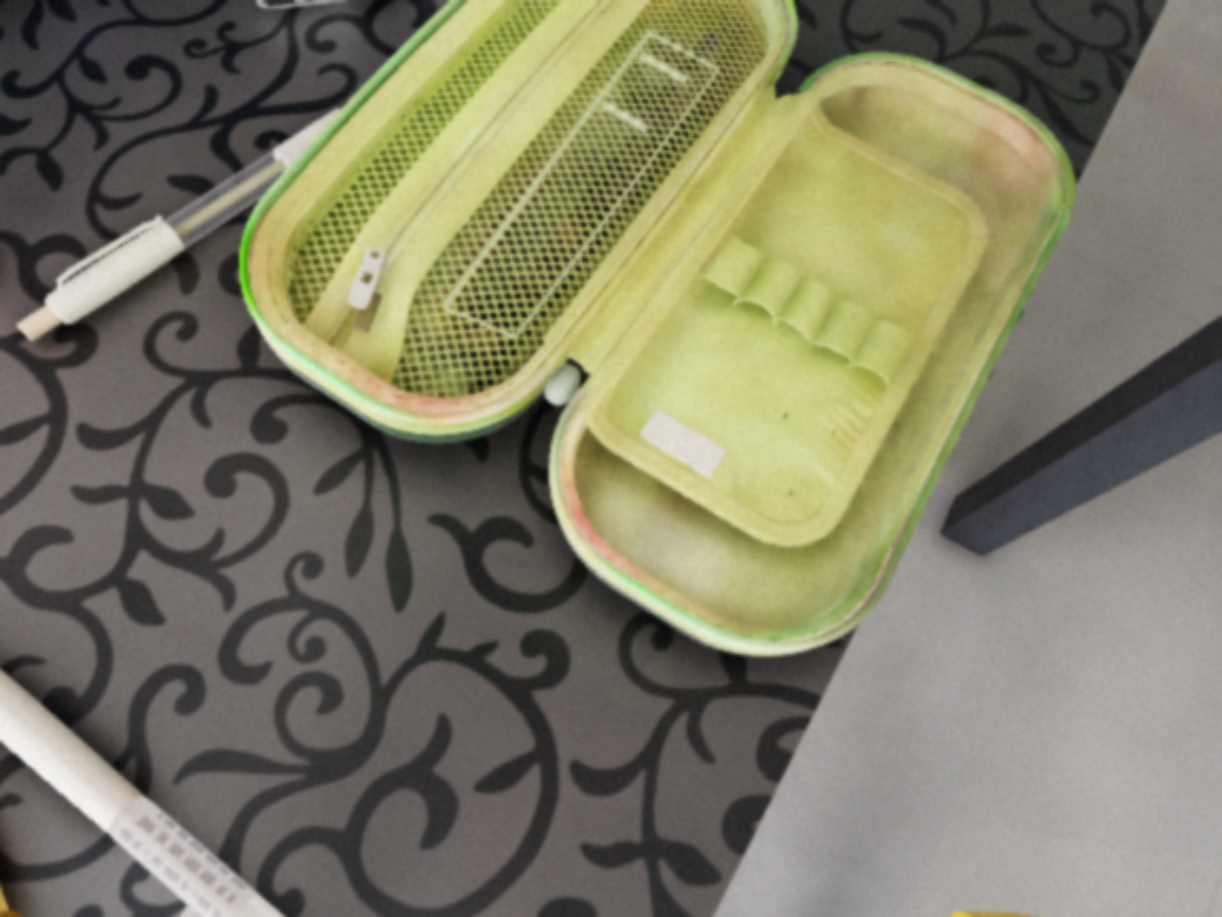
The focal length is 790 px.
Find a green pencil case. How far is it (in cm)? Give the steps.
Position in the image: (405, 291)
Edges: (337, 112), (963, 425)
Size in the image = sqrt((963 - 337)^2 + (425 - 112)^2) = 700 px
Physical size ≈ 21.6 cm
Depth = focal length * physical size / size in the image = 790 * 21.6 / 700 = 24.4 cm
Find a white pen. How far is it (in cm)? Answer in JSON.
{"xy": [248, 191], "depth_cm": 26.9}
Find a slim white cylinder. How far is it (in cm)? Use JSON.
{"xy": [191, 873], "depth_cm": 19.1}
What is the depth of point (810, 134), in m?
0.282
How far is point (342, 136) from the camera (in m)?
0.246
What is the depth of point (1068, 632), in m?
0.693
